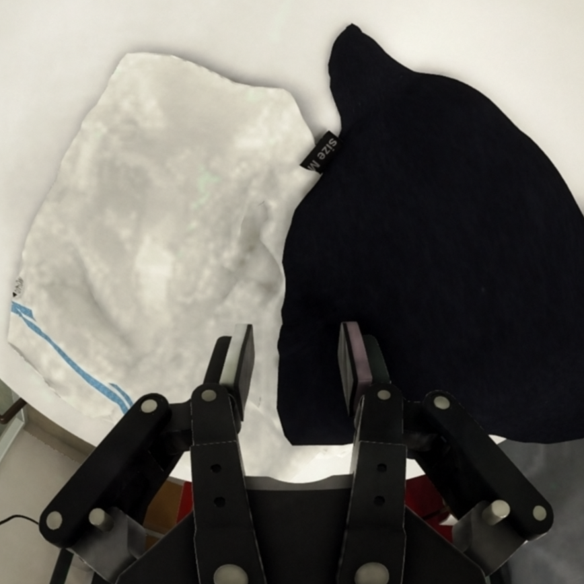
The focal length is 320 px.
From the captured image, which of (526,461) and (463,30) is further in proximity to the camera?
(526,461)

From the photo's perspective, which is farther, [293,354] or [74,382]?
[74,382]

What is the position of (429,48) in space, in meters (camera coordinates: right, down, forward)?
(0.072, -0.128, 0.122)

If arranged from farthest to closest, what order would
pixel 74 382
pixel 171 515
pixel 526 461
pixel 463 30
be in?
pixel 171 515 → pixel 526 461 → pixel 74 382 → pixel 463 30

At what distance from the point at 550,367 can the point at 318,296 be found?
0.417 feet

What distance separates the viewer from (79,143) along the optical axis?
14.5cm

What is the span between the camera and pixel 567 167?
0.475 ft

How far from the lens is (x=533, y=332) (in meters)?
0.119

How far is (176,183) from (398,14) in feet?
0.491

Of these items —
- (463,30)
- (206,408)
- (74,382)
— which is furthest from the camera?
(74,382)

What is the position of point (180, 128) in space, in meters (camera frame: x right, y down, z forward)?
(-0.056, -0.083, 0.140)

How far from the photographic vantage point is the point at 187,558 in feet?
0.161

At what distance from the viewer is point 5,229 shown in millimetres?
173

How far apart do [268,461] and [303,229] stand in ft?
0.436

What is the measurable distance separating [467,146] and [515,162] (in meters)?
0.024

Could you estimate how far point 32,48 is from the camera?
0.362 feet

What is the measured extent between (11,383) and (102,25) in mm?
377

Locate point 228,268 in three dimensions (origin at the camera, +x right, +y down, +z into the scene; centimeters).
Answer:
(-3.7, -1.4, 18.4)

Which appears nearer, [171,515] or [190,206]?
[190,206]

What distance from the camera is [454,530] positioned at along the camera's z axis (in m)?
0.062

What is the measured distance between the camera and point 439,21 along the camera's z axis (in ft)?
0.369

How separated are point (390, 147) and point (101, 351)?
20.7cm

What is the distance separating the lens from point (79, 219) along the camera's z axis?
0.533 ft
